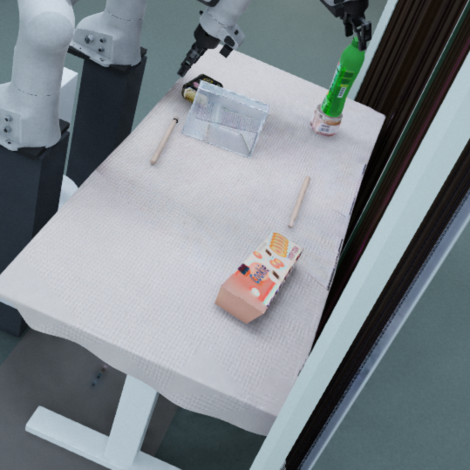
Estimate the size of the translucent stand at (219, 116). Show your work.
Physical size ~ 19.8 cm
Edge pixels: (191, 106), (260, 132)
Size in pixels = sqrt((260 - 191)**2 + (132 - 106)**2) = 74 px
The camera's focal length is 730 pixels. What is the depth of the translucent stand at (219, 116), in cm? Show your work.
Depth = focal length * physical size / size in pixels = 730 * 19.8 / 74 = 195.3 cm
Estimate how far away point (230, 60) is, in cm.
236.4
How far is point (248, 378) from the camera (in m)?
1.415
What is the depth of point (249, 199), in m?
1.842
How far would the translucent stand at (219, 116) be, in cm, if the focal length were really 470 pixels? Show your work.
Depth = focal length * physical size / size in pixels = 470 * 19.8 / 74 = 125.8 cm
